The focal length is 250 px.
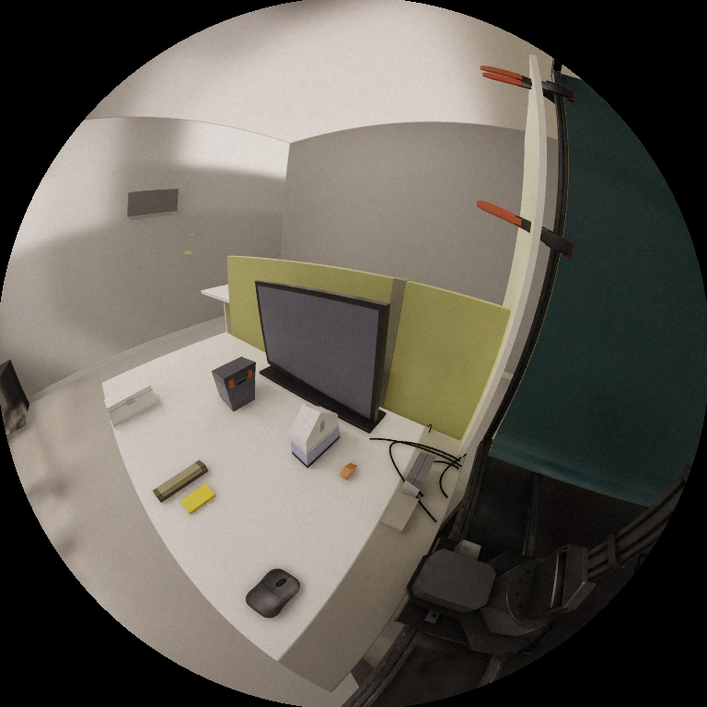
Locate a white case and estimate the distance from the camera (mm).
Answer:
(144, 396), 555 mm

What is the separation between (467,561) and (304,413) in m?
0.426

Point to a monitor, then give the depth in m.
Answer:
(324, 348), 0.634 m

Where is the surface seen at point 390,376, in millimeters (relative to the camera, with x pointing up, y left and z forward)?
(-71, -113, 735)

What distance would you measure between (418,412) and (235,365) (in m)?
0.572

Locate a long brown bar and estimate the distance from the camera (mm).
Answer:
(199,465), 438 mm

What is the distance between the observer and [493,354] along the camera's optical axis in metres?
0.542

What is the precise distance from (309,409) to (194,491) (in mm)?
324

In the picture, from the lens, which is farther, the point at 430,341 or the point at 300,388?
the point at 300,388

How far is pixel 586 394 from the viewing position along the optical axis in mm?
384

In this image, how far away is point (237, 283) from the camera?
101.3 centimetres

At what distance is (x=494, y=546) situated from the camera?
32.6 centimetres

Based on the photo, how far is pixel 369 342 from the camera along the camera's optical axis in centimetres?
53.7

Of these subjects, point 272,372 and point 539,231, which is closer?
point 539,231

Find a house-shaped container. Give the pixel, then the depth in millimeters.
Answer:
(307, 433), 483 millimeters

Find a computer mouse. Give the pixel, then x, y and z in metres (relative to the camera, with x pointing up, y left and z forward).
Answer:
(285, 585), at (-0.367, 0.107, 0.254)

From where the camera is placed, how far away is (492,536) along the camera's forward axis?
1.143 ft

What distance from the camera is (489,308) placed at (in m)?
0.514

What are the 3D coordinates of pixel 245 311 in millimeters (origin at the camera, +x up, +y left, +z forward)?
(192, 496, 1043)

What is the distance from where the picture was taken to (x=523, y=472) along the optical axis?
0.494m

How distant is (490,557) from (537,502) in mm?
205

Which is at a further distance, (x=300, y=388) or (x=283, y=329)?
(x=300, y=388)
